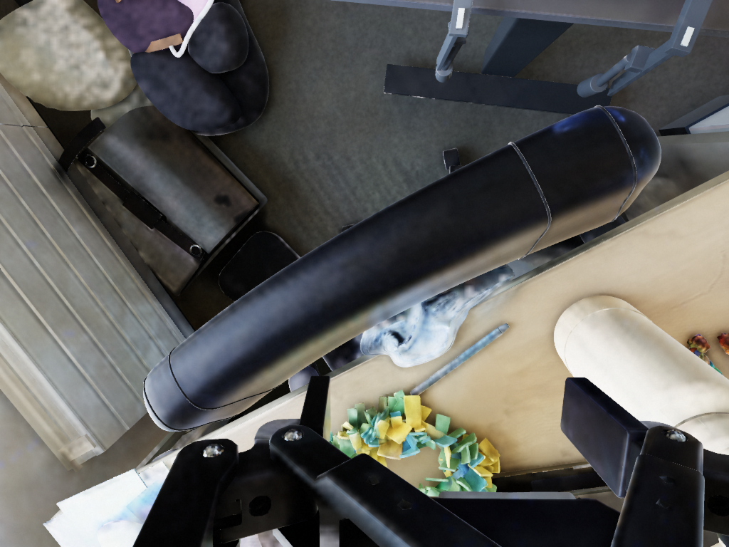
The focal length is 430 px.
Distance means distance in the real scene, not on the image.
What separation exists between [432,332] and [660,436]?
1.230 feet

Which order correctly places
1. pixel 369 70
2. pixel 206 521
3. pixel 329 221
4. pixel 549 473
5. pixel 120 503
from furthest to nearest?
pixel 329 221 > pixel 369 70 > pixel 120 503 > pixel 549 473 > pixel 206 521

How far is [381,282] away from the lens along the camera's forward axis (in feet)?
1.083

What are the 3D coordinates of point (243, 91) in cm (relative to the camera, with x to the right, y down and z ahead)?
(-31.2, -46.7, 109.4)

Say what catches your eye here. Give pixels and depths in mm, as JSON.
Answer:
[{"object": "black office chair", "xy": [588, 184], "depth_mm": 300}, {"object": "pen", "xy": [460, 360], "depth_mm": 499}]

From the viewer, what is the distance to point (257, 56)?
1.107m

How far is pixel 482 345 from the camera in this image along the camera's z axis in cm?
48.9

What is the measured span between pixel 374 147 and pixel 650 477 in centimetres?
116.3

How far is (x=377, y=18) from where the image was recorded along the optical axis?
3.592 ft

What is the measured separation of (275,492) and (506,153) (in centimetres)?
27.5

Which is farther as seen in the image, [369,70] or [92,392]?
[369,70]

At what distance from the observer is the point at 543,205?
30.6 centimetres

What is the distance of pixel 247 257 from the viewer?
4.112 ft

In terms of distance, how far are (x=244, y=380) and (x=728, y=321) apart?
0.503m

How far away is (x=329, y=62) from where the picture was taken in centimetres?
113.9

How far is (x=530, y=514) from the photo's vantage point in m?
0.086

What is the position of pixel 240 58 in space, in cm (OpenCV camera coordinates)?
(-29.9, -52.0, 103.2)

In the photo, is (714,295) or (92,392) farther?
(92,392)
